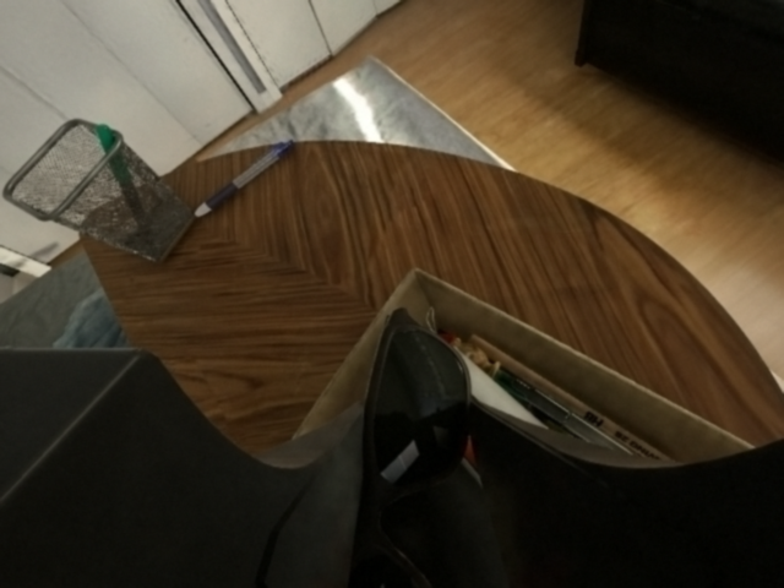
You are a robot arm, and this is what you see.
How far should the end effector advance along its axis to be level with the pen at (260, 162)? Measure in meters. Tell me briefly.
0.333 meters or so.
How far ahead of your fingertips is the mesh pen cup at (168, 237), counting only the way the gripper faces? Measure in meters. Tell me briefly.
0.269 meters or so.
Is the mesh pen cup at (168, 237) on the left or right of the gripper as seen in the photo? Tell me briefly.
left
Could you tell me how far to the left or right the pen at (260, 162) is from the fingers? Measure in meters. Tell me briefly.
0.160 meters left.
